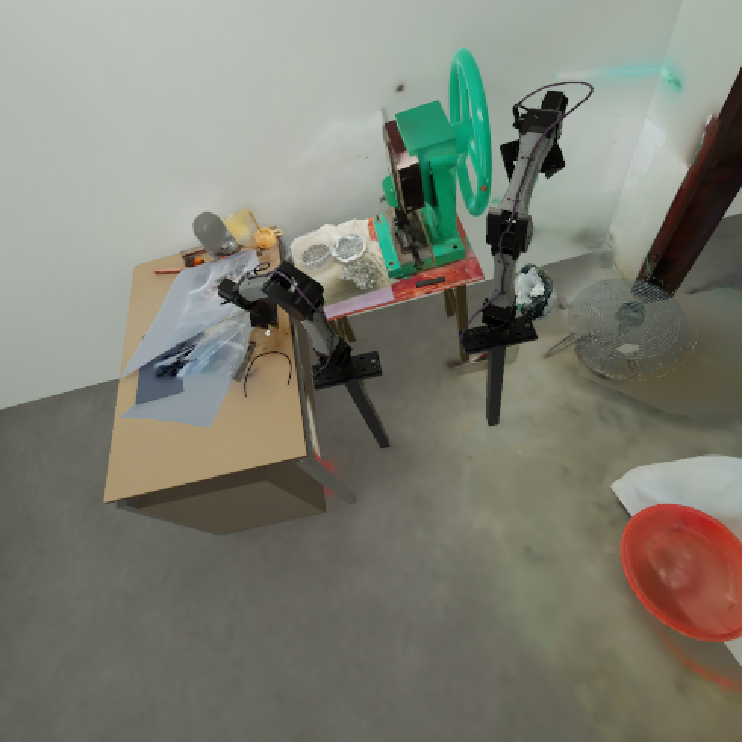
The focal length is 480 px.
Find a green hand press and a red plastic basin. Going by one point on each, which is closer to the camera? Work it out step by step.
Green hand press: pixel (442, 143), depth ≈ 125.5 cm
Red plastic basin: pixel (657, 559), depth ≈ 157.0 cm
Compare the depths: 125.5 < 157.0
Closer to the camera: green hand press
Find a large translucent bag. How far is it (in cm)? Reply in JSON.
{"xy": [191, 318], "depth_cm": 159.7}
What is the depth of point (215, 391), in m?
1.501
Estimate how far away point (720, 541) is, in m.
1.524
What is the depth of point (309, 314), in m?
1.152
